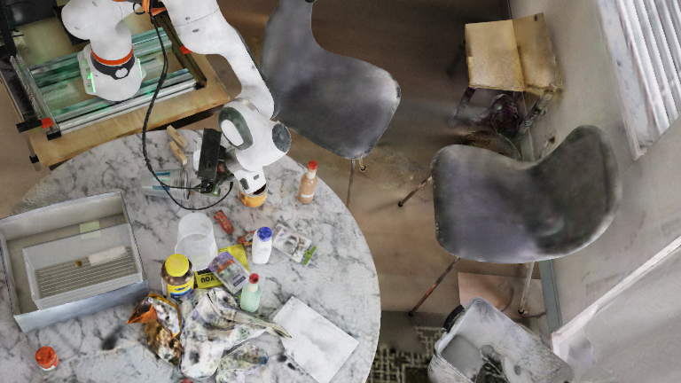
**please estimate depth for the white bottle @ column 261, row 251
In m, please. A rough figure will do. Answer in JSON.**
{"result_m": 1.8}

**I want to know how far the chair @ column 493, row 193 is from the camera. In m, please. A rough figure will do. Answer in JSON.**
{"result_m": 2.5}

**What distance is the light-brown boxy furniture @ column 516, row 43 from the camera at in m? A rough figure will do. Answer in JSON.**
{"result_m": 3.2}

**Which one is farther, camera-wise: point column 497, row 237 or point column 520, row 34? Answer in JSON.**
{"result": "point column 520, row 34"}

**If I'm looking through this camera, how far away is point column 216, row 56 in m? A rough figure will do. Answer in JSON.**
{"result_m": 3.2}

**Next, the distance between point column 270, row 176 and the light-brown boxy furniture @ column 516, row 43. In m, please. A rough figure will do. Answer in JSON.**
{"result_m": 1.6}

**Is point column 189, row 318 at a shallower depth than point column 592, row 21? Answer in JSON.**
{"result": true}

